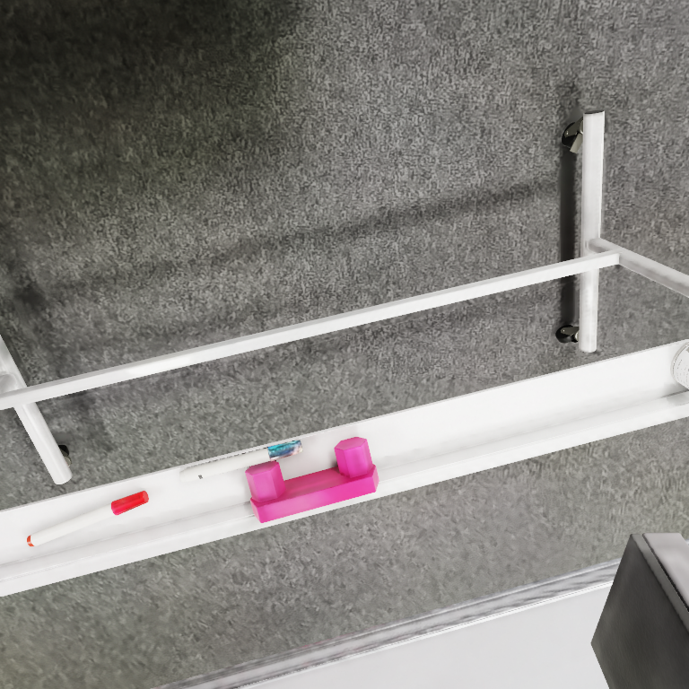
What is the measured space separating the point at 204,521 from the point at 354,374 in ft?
2.53

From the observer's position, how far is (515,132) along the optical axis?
1.18m

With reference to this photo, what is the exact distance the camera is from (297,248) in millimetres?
1199

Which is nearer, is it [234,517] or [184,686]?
[184,686]

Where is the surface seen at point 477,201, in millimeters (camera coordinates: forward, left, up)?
(1226, -298, 320)

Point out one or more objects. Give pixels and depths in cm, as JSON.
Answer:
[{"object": "white marker", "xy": [85, 522], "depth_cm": 59.4}, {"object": "pink block", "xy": [271, 498], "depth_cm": 59.1}]

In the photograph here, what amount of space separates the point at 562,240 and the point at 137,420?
109.9 cm

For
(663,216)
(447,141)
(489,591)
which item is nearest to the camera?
(447,141)

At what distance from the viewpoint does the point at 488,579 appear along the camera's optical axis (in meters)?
1.78

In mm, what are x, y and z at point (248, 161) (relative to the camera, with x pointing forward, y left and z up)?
(1105, 195, 368)

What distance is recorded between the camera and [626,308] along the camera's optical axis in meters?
1.42

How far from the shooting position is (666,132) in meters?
1.23

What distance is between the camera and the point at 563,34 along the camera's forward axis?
1107 mm

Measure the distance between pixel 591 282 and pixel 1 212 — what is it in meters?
1.25

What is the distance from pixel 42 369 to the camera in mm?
1215

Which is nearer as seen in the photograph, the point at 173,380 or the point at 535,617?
the point at 535,617

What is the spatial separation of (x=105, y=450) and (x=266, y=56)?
95.9 centimetres

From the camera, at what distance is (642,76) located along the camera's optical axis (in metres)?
1.17
